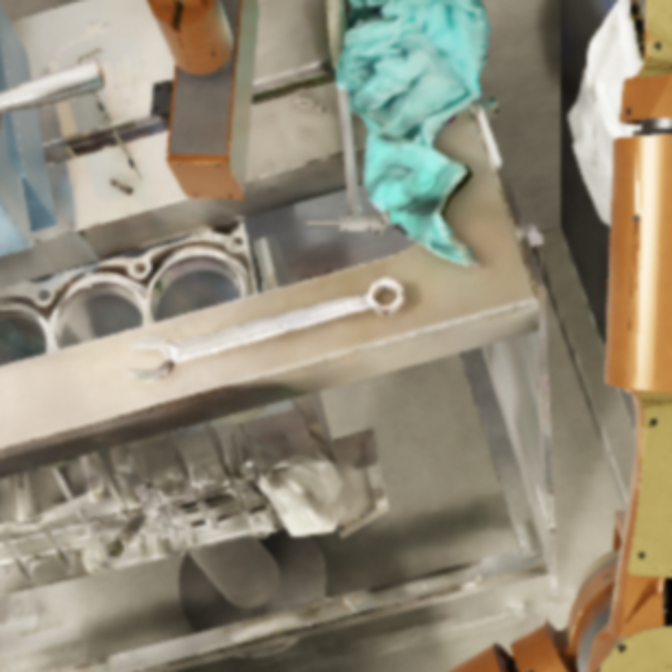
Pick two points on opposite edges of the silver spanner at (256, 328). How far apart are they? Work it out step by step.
Real size ~ 20.0 cm
Endpoints: (164, 355), (401, 287)
Size in the image = sqrt((401 - 164)**2 + (355 - 287)**2) = 247 px
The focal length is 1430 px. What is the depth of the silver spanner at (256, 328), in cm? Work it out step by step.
Distance = focal length * real size / size in the image = 1430 * 20.0 / 247 = 115.8 cm
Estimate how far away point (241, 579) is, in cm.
194.4
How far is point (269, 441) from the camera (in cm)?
138.4
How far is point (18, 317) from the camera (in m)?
1.324
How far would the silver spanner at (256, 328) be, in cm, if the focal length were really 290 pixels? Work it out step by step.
Distance = focal length * real size / size in the image = 290 * 20.0 / 247 = 23.5 cm
